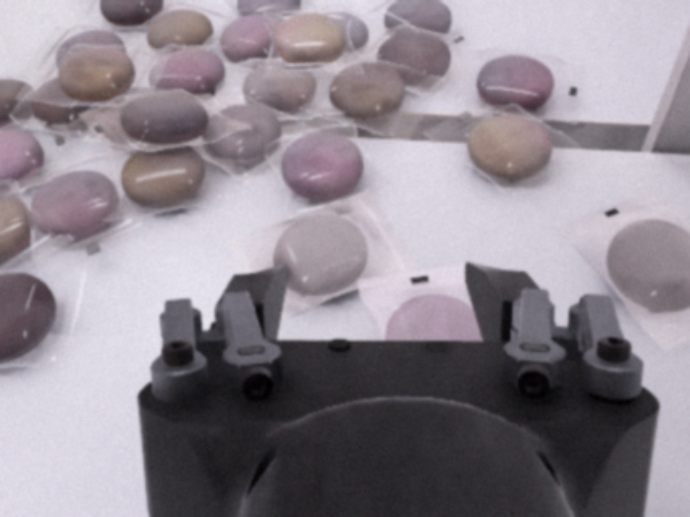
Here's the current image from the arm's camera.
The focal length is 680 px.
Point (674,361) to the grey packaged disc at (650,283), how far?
Between point (674,361) and the grey packaged disc at (650,283), the distance is 36 mm.
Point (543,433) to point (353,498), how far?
Between point (543,433) and point (353,498), the distance is 46 mm.
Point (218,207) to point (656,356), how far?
Between point (218,207) and point (656,356), the distance is 231 mm.
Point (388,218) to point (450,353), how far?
Between point (388,218) and point (450,353), the distance is 230 mm.
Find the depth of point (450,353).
In camera coordinates, point (450,353) has a depth of 140 mm.
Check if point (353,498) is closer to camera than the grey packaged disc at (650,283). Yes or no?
Yes.
